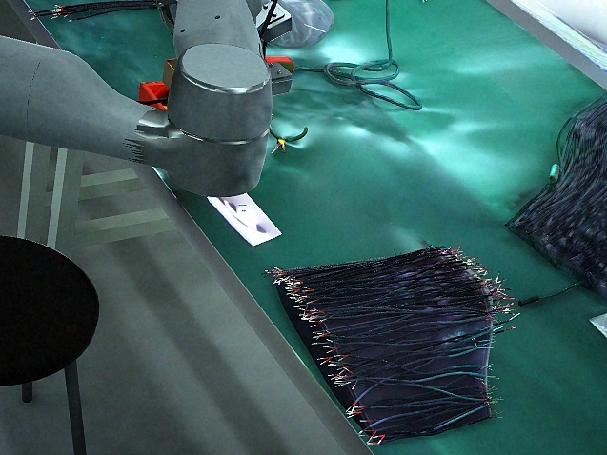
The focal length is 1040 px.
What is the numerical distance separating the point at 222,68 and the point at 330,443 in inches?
57.89

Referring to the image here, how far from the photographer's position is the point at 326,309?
133.3 centimetres

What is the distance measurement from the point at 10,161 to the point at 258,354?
0.886 metres

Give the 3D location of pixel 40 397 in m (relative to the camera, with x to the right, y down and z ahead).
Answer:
(-0.541, 0.350, 2.145)

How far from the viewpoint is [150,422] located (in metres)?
2.163

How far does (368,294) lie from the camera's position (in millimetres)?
1370

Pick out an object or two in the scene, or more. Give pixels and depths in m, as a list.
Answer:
- white paper sheet (257, 223): 1.532 m
- power cord (354, 79): 1.934 m

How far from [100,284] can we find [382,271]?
1.189m

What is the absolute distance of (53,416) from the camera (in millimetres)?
2115

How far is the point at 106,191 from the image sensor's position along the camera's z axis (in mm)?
2480

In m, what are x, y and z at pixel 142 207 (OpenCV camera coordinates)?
(-0.421, -0.051, 2.724)

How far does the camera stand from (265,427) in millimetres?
2227

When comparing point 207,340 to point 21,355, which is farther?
point 207,340

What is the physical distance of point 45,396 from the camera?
215.0 centimetres

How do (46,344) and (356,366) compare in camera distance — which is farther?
(46,344)

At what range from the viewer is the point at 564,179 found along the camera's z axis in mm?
1833

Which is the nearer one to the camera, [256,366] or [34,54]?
[34,54]

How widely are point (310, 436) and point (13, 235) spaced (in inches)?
34.60
